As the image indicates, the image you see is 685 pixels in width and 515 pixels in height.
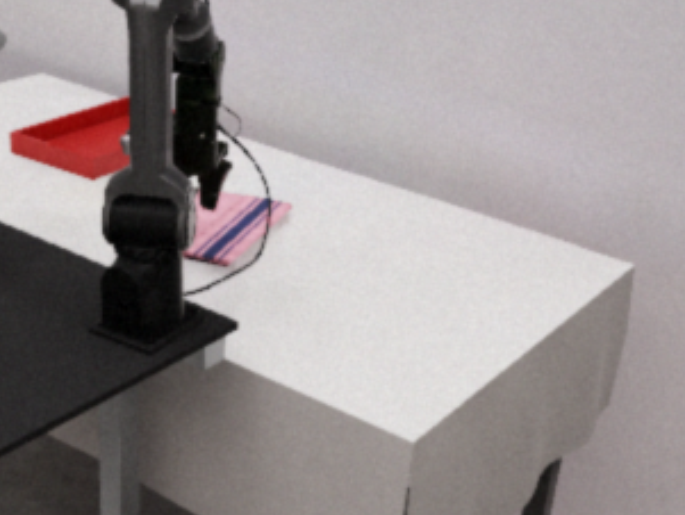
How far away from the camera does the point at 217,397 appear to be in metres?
1.453

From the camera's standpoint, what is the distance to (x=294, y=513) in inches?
56.47

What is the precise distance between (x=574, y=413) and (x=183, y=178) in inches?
30.67

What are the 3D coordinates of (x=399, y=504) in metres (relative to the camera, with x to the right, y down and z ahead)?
(0.067, 0.292, 1.325)

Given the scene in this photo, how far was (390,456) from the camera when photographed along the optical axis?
1.313 meters

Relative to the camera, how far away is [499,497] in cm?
156.2

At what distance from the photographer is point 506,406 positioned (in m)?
1.490

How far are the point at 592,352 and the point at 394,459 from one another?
518 mm

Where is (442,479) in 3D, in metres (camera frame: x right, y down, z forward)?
(0.121, 0.269, 1.361)

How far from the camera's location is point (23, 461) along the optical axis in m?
2.429

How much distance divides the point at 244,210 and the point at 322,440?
56.1cm

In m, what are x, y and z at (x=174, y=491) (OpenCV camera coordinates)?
(-0.235, 0.325, 1.559)

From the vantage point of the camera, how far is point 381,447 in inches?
51.84

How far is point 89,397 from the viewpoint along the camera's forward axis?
3.856 feet

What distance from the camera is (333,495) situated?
1.386 m

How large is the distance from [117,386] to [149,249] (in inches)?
6.29

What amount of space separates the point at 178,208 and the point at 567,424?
77.5cm
